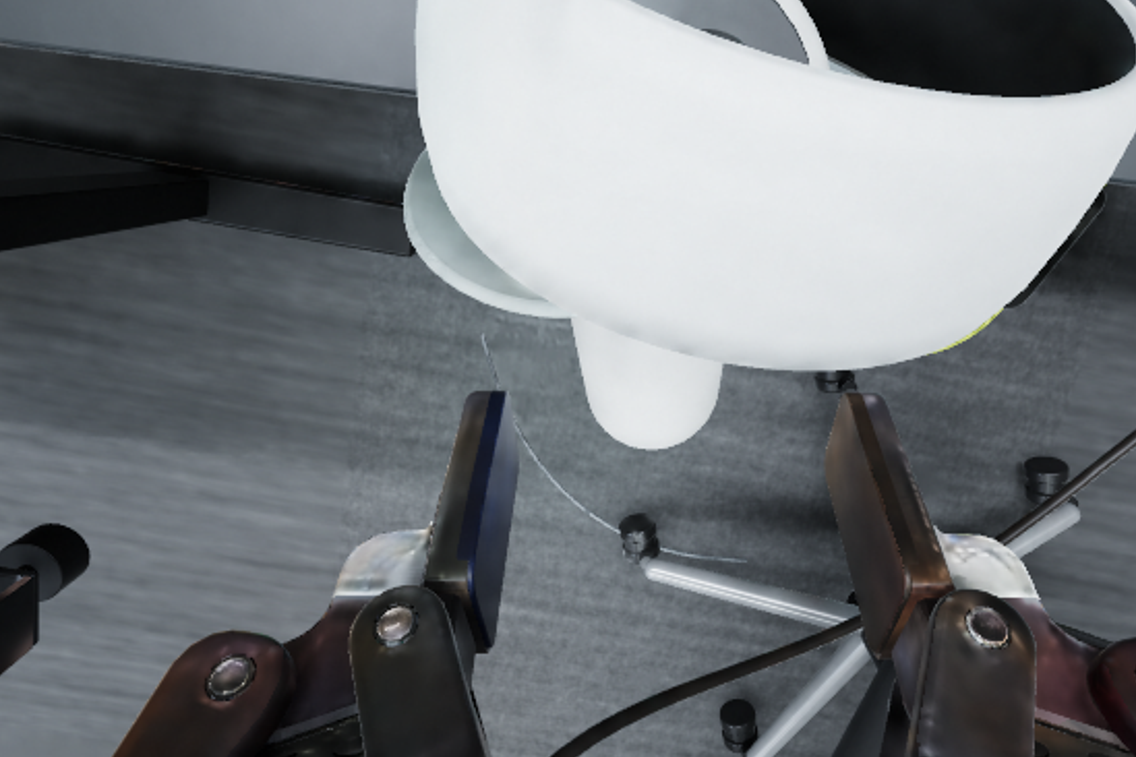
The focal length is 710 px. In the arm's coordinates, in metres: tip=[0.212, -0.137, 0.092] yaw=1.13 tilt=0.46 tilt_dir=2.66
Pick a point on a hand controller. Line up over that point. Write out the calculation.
Hand controller: at (990, 73)
Going straight down, the gripper lands at: (670, 384)
Offset right in the picture ≈ 0.047 m
Offset up in the picture ≈ 0.058 m
Picture right, in the arm's axes = (cos(yaw), sin(yaw)) = (cos(1.13), sin(1.13)) = (0.427, 0.904)
Picture up, in the arm's axes = (-sin(yaw), cos(yaw)) = (-0.904, 0.427)
Move = offset right × picture right + offset up × picture up = 0.047 × (0.427, 0.904) + 0.058 × (-0.904, 0.427) = (-0.032, 0.067) m
Goal = tip + move = (0.212, -0.137) + (-0.032, 0.067) = (0.180, -0.070) m
Length of the move = √((-0.032)² + 0.067²) = 0.074 m
Lined up before moving (within 0.02 m)? 0.074 ≥ 0.02, so no
